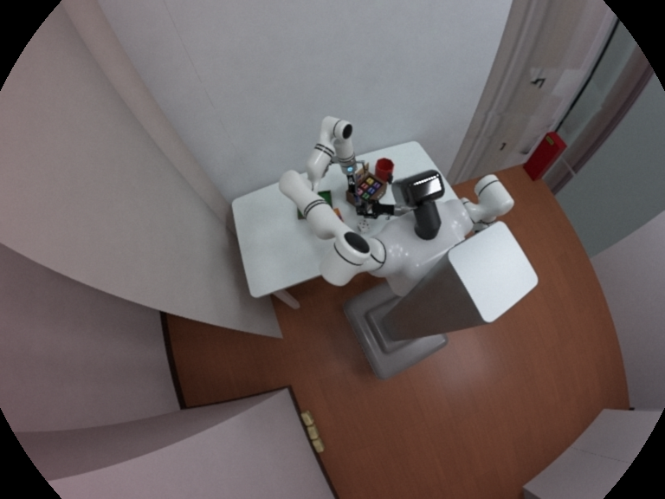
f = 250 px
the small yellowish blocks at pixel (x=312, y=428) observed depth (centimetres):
141.0
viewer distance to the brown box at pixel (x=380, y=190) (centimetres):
117.5
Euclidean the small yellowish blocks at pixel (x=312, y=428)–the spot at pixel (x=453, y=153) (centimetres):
219.5
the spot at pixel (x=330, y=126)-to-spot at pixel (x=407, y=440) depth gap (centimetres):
72.1
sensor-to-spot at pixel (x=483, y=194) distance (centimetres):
60.8
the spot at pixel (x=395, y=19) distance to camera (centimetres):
67.1
